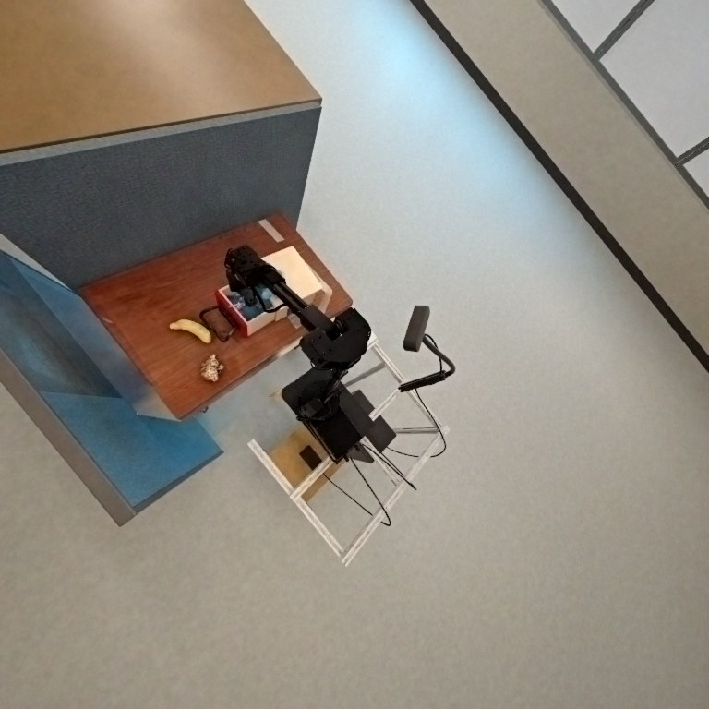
the point at column 172, row 293 vs the point at column 163, row 121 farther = the point at column 163, row 121
the point at column 72, row 104 → the drawer at pixel column 237, row 322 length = 797mm
the point at column 387, row 467 z-depth = 791mm
the point at column 286, row 279 or the point at column 256, row 231 in front = the point at column 286, row 279
Distance (the point at column 163, row 121, the point at column 256, row 231) = 442mm
sensor-to-drawer at pixel column 237, row 322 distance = 666mm
the point at column 135, row 105 distance to camera = 796mm
